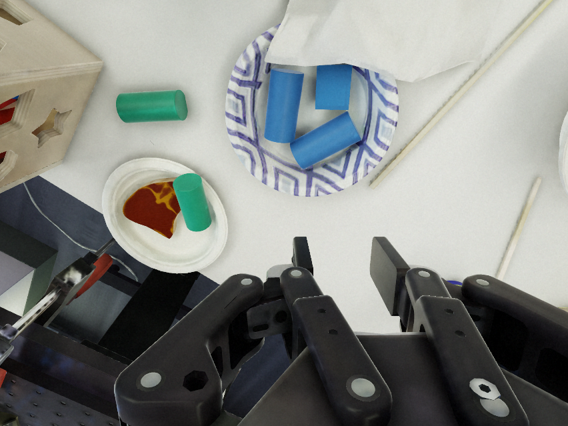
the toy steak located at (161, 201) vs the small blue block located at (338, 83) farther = the toy steak
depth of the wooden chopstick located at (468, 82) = 28.2 centimetres
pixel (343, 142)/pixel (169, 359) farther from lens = pixel (343, 142)
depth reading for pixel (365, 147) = 30.0 centimetres
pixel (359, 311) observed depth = 42.5 centimetres
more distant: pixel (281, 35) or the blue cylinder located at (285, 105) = the blue cylinder located at (285, 105)
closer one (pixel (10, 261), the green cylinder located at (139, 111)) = the green cylinder located at (139, 111)
